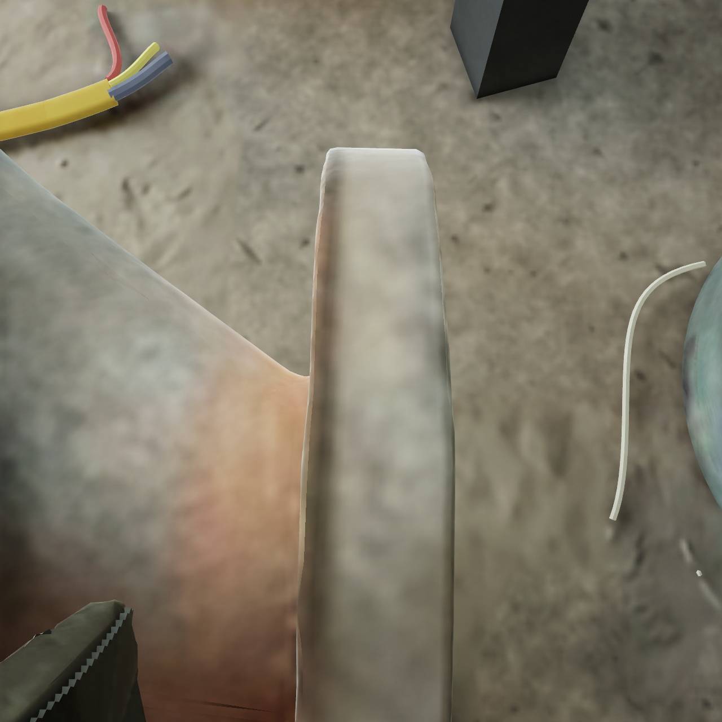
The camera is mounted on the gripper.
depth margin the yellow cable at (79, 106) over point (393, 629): 327 millimeters
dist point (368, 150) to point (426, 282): 50 millimeters
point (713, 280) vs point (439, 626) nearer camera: point (439, 626)
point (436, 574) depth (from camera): 106 millimeters
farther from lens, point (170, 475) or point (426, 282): point (170, 475)
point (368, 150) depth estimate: 164 millimeters
